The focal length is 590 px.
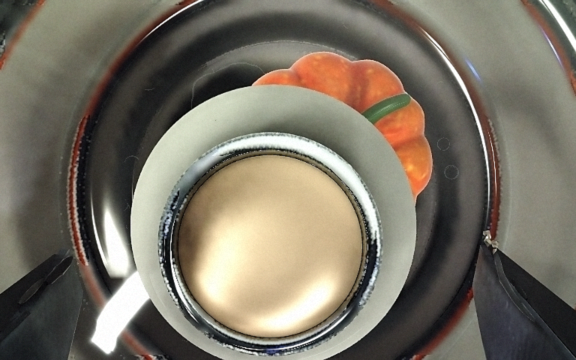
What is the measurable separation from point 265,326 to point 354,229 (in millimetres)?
26

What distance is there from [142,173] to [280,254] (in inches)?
1.84

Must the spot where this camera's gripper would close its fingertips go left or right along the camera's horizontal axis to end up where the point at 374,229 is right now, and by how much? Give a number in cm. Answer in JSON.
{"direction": "right", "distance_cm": 2.0}

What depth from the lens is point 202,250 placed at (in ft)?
0.37

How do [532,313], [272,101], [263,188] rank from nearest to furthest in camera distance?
[532,313] < [263,188] < [272,101]

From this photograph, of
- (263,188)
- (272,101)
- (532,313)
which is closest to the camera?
(532,313)

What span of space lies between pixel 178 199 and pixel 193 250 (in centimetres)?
1.1

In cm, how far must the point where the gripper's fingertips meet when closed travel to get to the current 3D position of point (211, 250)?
1.3

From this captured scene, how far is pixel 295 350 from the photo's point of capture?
0.384ft

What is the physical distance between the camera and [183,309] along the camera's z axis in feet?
0.38

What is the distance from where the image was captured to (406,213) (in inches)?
5.56

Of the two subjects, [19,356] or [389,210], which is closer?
[19,356]

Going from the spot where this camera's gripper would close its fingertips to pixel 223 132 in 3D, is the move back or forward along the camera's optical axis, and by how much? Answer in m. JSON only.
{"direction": "forward", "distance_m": 0.026}

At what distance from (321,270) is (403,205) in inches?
1.44

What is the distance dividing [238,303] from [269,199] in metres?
0.02

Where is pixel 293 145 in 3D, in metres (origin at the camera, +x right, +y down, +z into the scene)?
(0.001, -0.007, 0.114)

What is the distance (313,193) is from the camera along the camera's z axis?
0.11 meters

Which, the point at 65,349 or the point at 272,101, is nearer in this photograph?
the point at 65,349

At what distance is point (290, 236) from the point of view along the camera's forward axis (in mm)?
113

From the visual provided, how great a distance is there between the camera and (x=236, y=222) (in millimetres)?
113

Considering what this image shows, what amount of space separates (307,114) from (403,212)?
0.108 ft

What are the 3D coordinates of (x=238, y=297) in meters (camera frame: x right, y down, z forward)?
(-0.010, 0.023, 0.114)

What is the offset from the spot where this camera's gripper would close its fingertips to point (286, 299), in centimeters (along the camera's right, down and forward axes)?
(0.2, 0.6, 0.1)

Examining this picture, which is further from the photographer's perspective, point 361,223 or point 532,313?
point 361,223

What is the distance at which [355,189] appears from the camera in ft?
0.38

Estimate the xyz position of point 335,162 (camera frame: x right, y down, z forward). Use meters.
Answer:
(0.009, -0.003, 0.115)

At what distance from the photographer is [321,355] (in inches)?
5.65
